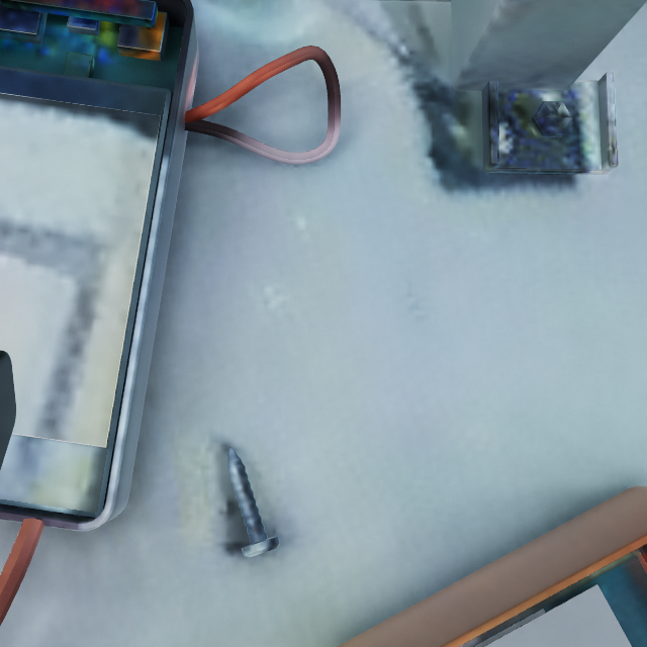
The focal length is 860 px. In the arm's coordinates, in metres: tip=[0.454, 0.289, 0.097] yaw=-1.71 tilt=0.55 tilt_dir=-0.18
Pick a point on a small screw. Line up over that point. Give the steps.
Small screw: pixel (240, 483)
Spot straight below the gripper: (288, 423)
Gap right in the image ~ -0.014 m
Gap up in the image ~ -0.017 m
Image right, in the arm's axes = (cos(yaw), sin(yaw)) = (cos(-1.71), sin(-1.71)) = (-0.139, -0.990)
Image up, in the arm's axes = (-sin(yaw), cos(yaw)) = (0.990, -0.139)
Move = gap right * image right + gap up * image up = -0.014 * (-0.139, -0.990) + (-0.017) * (0.990, -0.139) = (-0.015, 0.016) m
Target = tip + move = (0.454, 0.289) + (-0.015, 0.016) = (0.439, 0.305) m
Length of the move = sqrt((-0.015)**2 + 0.016**2) = 0.022 m
Already lined up (within 0.02 m)? 0.022 >= 0.02, so no
